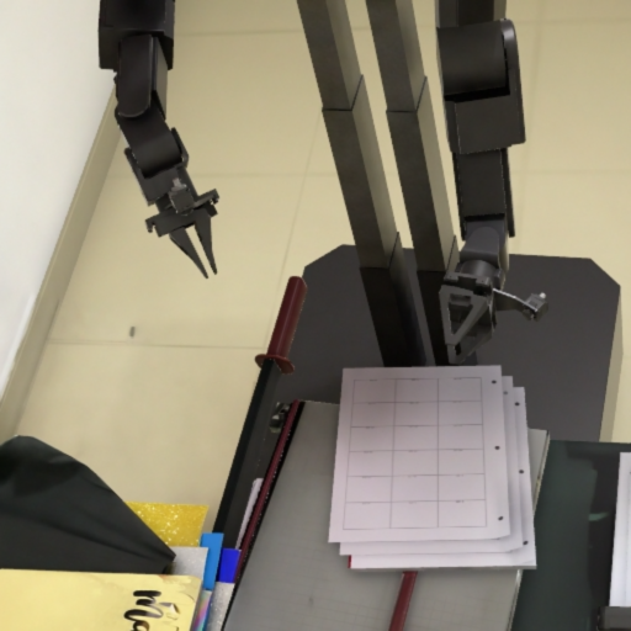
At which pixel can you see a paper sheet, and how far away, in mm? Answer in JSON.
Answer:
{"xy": [431, 462], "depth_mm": 1837}

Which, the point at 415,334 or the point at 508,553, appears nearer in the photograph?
the point at 508,553

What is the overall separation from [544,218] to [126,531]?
1587 mm

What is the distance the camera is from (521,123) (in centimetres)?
196.5

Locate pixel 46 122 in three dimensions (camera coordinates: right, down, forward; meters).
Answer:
(-0.587, -0.421, 3.130)

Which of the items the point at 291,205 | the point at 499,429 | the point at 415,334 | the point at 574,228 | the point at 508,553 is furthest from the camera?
the point at 291,205

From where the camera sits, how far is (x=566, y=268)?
8.767ft

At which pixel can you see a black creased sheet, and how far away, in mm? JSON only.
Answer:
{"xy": [38, 481], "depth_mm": 1795}

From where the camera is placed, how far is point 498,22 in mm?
1898

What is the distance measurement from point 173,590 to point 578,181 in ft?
5.693

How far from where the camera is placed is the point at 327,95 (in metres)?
2.016

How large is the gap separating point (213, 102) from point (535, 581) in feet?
6.631

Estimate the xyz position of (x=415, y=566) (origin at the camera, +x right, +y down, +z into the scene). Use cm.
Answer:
(12.2, 30.5, 174.8)

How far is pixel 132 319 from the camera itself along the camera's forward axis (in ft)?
10.273

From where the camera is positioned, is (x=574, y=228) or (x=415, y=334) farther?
(x=574, y=228)

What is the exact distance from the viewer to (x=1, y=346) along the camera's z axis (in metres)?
2.947

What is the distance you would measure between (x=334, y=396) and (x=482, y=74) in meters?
0.836

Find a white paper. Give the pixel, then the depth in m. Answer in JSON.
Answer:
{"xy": [619, 597], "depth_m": 1.656}

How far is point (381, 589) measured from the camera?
5.768 ft

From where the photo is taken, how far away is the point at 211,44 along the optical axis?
366.4cm
